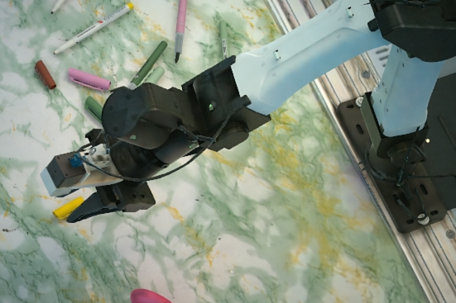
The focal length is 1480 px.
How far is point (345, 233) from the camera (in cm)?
190.0
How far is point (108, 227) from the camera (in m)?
1.87
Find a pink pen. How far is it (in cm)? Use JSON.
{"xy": [178, 49], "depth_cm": 198.2}
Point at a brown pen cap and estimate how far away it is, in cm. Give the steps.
Location: (40, 67)
Edges: (37, 62), (52, 89)
Span in pixels = sqrt((52 - 37)^2 + (89 - 62)^2) = 31 px
True span: about 4.1 cm
Depth = focal length * true span / span in pixels = 1480 * 4.1 / 31 = 195.7 cm
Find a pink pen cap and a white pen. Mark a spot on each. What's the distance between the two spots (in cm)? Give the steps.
Pink pen cap: at (92, 79), depth: about 194.8 cm
White pen: at (117, 12), depth: about 199.9 cm
Offset in the image plane: about 9.9 cm
Depth offset = 199.9 - 194.8 = 5.1 cm
Straight-line distance = sqrt(offset in the image plane^2 + depth offset^2) = sqrt(9.9^2 + 5.1^2) = 11.1 cm
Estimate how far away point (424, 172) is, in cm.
193.5
